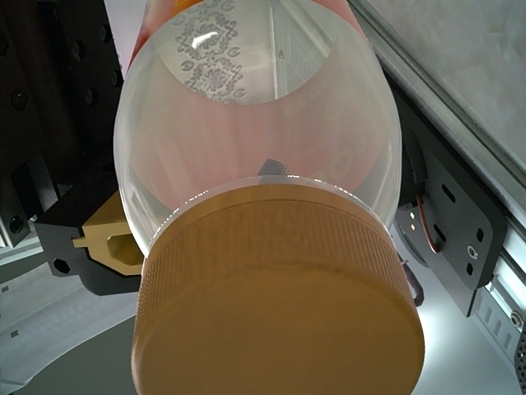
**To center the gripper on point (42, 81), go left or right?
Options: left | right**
left

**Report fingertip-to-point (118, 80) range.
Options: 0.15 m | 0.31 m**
0.15 m

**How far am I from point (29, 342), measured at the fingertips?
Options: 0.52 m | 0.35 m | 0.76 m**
0.35 m

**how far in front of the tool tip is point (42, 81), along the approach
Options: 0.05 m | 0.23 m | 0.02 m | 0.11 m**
0.11 m

